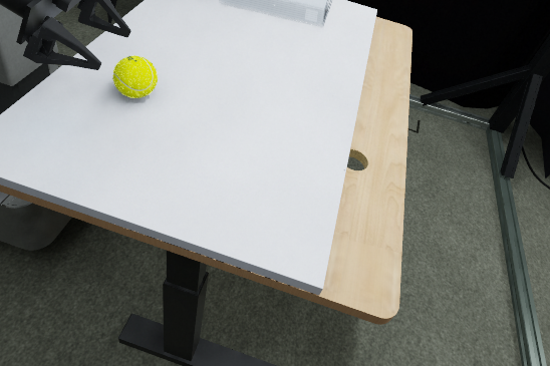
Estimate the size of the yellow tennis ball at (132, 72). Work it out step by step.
True size ~ 6.5 cm
Endpoints: (125, 57), (144, 96)
Apparent size = sqrt((144 - 125)**2 + (96 - 57)**2) = 43 px
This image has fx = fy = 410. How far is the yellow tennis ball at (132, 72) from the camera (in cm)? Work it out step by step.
Depth = focal length * true size / apparent size = 410 * 6.5 / 43 = 62.0 cm
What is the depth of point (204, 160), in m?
0.594
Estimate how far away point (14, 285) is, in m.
1.062
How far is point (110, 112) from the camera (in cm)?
62.9
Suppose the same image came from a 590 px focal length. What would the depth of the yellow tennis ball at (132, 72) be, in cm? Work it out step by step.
Depth = focal length * true size / apparent size = 590 * 6.5 / 43 = 89.2 cm
